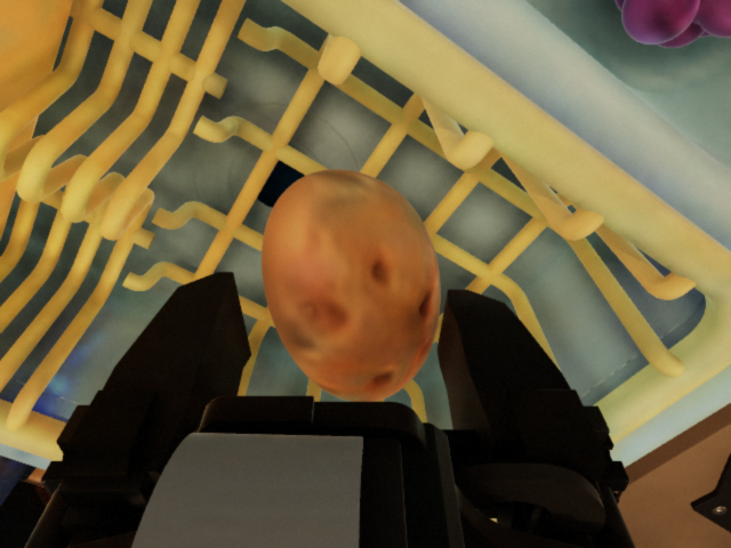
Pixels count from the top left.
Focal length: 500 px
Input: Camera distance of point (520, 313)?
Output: 5.8 inches.
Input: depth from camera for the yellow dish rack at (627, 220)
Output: 3.3 inches.
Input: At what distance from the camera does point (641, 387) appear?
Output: 4.4 inches.
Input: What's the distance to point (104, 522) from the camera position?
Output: 3.1 inches.
